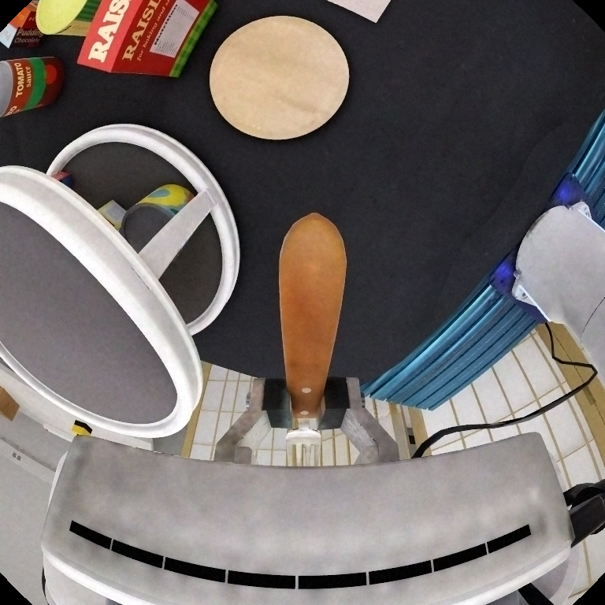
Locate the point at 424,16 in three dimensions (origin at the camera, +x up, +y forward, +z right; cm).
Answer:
(26.7, 14.4, 11.4)

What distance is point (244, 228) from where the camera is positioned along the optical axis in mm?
301

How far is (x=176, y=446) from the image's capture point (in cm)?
158.8

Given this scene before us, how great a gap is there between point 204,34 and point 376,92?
6.81 inches

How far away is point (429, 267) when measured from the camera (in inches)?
12.97

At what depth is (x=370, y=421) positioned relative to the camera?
100 mm

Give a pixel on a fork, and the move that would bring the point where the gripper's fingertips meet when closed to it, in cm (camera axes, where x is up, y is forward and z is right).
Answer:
(301,320), offset (3.3, -4.0, -0.2)

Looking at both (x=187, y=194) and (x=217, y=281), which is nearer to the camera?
(x=187, y=194)

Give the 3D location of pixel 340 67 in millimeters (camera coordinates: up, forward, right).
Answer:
(206, 183, 34)

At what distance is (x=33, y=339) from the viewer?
0.574ft

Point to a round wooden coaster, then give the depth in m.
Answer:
(284, 89), 0.198 m

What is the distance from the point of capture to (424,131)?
8.84 inches

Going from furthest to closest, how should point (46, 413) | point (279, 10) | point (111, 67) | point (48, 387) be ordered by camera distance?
point (46, 413)
point (48, 387)
point (279, 10)
point (111, 67)

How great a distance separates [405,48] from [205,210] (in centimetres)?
24.5

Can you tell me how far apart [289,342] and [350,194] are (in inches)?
9.01

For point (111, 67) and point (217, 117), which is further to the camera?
point (217, 117)

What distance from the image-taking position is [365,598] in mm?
17

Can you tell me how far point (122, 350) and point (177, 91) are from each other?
241 millimetres

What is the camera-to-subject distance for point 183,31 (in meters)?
0.133
